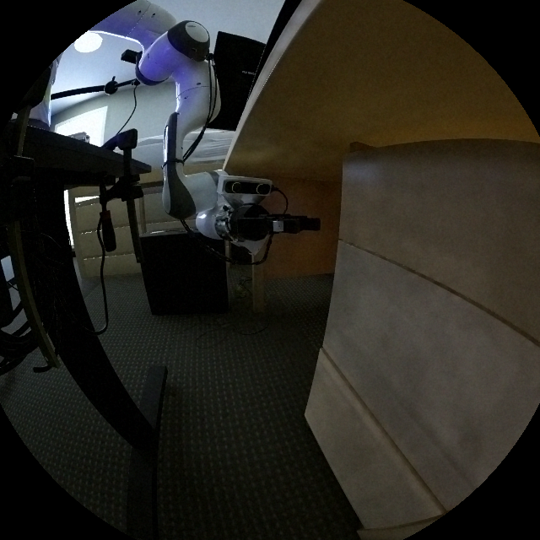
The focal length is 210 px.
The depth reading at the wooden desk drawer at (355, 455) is 25.2 centimeters.
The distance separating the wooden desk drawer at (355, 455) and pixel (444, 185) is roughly 43.8 centimeters.
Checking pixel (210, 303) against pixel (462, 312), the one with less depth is pixel (462, 312).
